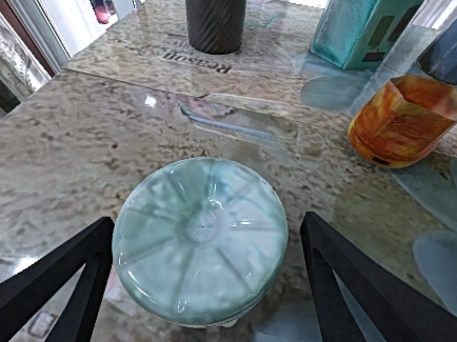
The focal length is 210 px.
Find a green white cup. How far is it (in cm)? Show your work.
Position in the image: (201, 256)
Edge pixels: (161, 318), (239, 163)
Apparent span = sqrt((239 - 161)^2 + (318 - 163)^2) = 174 px
Physical span: about 6.1 cm
Depth = focal length * physical span / apparent span = 210 * 6.1 / 174 = 7.4 cm
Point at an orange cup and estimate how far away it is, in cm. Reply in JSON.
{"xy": [408, 111], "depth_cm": 15.1}
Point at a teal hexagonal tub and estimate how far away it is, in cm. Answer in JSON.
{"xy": [344, 27], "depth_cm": 25.3}
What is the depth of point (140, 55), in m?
0.27
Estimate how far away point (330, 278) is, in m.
0.08
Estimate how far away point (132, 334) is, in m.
0.12
